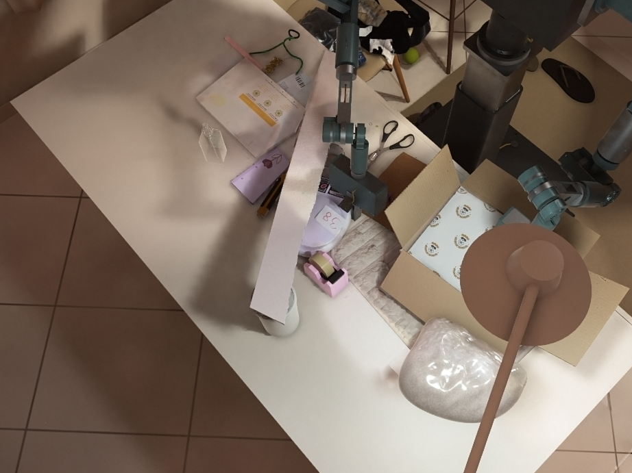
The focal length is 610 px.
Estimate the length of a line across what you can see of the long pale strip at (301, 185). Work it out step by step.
True size ≈ 8.7 cm
Edge pixels: (283, 181), (318, 190)
Size in the image = sqrt((318 - 283)^2 + (190 - 181)^2) = 36 px
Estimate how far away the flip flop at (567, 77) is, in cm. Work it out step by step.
True size ≈ 28.2 cm
Edge pixels: (548, 58), (592, 101)
Size in the image = sqrt((592 - 548)^2 + (101 - 58)^2) = 62 px
Distance = focal length * true size / size in the image = 610 * 28.2 / 62 = 277.5 cm
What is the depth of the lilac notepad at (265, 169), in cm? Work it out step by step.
True size ≈ 15.9 cm
Edge pixels: (241, 193), (282, 153)
Size in the image = sqrt((282 - 241)^2 + (193 - 153)^2) = 57 px
Distance = focal length * true size / size in the image = 610 * 15.9 / 57 = 170.2 cm
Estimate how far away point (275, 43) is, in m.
1.83
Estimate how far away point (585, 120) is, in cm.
261.1
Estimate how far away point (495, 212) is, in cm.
146.5
